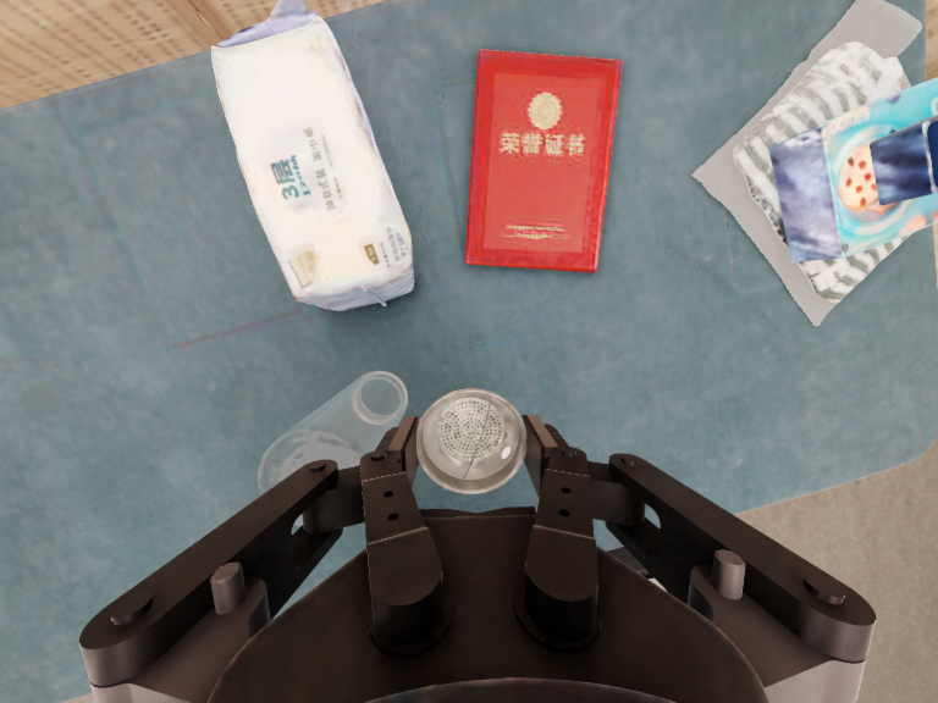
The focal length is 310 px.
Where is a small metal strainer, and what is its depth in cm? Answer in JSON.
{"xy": [451, 453], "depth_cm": 15.7}
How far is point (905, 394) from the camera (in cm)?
41.2
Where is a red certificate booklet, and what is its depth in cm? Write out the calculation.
Position in the image: (553, 118)
Edge pixels: (471, 156), (609, 166)
Apparent span = sqrt((609 - 471)**2 + (166 - 156)**2) = 138 px
Physical span ~ 15.4 cm
Distance from the camera = focal length * physical span / apparent span = 310 * 15.4 / 138 = 34.6 cm
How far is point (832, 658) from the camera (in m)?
0.05
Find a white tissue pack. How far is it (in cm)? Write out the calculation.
Position in the image: (293, 111)
Edge pixels: (246, 184), (373, 137)
Apparent span = sqrt((373 - 246)**2 + (184 - 137)**2) = 135 px
Physical span ~ 11.2 cm
Distance from the camera = focal length * physical span / apparent span = 310 * 11.2 / 135 = 25.7 cm
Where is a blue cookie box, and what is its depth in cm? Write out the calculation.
Position in the image: (831, 225)
Edge pixels: (843, 113), (891, 241)
Apparent span = sqrt((891 - 843)**2 + (241 - 113)**2) = 137 px
Physical span ~ 13.9 cm
Distance from the camera = focal length * physical span / apparent span = 310 * 13.9 / 137 = 31.5 cm
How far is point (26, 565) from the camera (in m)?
0.39
